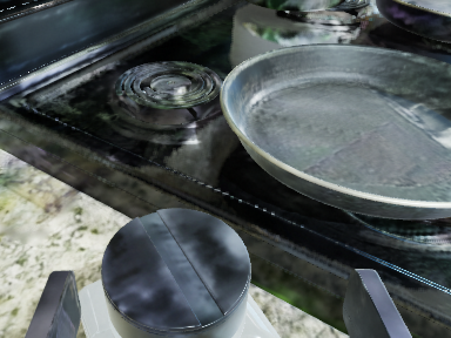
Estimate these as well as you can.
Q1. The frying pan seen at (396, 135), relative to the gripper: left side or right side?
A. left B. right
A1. B

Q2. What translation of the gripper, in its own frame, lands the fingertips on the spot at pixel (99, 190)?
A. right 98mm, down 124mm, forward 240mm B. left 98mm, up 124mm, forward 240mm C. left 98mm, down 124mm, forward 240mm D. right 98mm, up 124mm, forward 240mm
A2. C

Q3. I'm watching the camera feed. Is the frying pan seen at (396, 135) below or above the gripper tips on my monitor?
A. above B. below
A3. A

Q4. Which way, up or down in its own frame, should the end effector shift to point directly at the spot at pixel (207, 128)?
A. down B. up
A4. A

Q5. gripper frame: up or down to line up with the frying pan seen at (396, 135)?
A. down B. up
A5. A

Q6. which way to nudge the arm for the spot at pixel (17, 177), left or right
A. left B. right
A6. A

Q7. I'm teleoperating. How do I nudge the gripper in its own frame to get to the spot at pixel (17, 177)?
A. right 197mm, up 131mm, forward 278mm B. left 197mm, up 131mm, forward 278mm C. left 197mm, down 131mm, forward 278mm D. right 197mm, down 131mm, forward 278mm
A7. C

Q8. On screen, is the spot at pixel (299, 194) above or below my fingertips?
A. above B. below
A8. A

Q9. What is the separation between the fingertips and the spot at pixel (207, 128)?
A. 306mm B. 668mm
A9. A

